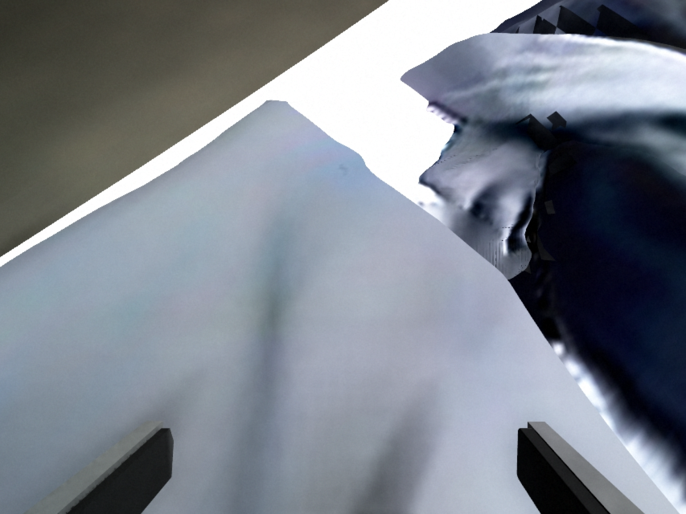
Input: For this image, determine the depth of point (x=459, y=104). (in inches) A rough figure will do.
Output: Approximately 12 in.
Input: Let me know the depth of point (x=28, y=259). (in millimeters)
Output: Approximately 181 mm.
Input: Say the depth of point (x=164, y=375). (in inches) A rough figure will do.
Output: Approximately 5 in.
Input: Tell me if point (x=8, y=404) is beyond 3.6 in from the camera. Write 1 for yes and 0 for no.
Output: 1
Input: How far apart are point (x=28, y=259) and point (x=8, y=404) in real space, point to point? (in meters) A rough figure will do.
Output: Approximately 0.08 m.
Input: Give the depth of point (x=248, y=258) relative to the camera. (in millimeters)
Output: Approximately 169 mm.
